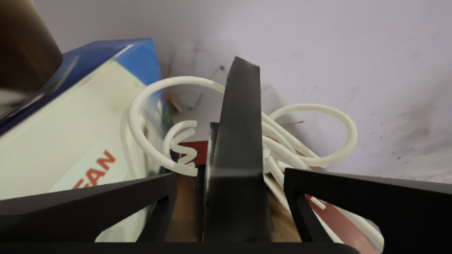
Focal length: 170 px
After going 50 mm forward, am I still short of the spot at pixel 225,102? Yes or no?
No
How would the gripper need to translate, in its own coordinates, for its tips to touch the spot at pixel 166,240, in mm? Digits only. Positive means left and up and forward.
(51, -67, 26)
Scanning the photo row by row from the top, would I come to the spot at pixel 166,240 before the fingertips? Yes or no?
No
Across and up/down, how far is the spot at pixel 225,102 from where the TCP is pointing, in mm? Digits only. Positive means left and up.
(3, 44)
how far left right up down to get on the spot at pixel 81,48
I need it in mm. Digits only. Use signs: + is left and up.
(139, 92)
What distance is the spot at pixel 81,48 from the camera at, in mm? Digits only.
163
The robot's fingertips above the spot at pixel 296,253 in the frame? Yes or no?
Yes
